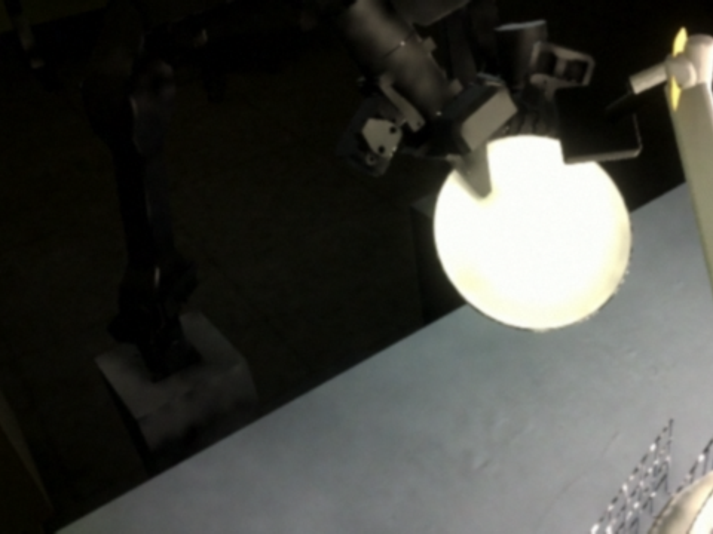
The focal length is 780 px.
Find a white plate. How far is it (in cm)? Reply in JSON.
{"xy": [541, 233], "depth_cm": 70.6}
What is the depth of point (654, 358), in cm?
91.3
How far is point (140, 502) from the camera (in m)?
0.792
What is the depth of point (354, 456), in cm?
82.3
